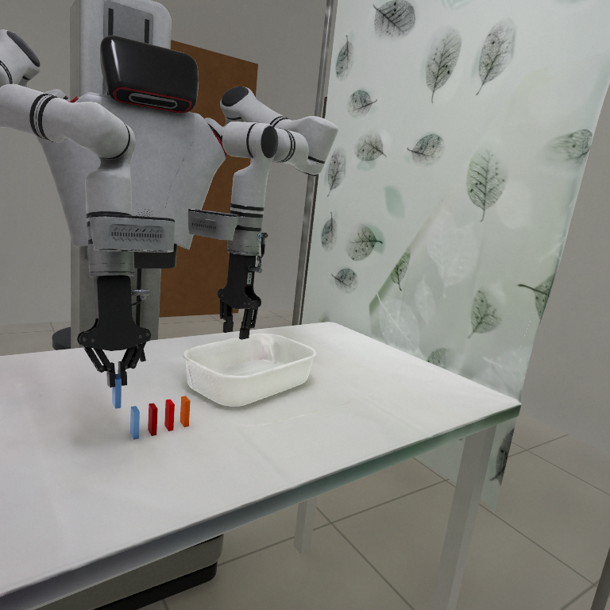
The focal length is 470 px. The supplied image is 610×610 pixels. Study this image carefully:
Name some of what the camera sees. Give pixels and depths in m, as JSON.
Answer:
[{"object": "white plastic container", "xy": [258, 376], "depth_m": 0.790}]

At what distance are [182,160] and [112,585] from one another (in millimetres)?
1012

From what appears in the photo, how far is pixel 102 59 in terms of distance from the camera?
2.773 feet

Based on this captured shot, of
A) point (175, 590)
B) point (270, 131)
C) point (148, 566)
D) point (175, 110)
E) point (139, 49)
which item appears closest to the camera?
point (270, 131)

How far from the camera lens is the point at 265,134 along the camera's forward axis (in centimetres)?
74.9

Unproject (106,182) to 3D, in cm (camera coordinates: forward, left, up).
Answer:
(60.4, 25.5, 15.8)

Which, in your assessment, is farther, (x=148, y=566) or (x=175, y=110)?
(x=148, y=566)

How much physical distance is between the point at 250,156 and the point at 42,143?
43.3cm

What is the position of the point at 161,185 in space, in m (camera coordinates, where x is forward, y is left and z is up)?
(0.973, 0.297, 0.248)

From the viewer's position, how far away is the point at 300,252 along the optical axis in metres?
1.78

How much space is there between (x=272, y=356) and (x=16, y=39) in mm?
740

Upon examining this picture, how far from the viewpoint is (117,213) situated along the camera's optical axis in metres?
0.61

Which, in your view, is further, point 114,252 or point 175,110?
point 175,110

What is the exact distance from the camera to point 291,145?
2.728ft

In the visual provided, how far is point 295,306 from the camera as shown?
1830mm

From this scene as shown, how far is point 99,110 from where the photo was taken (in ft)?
1.90

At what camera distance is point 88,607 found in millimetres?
1112

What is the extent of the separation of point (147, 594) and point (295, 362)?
828 millimetres
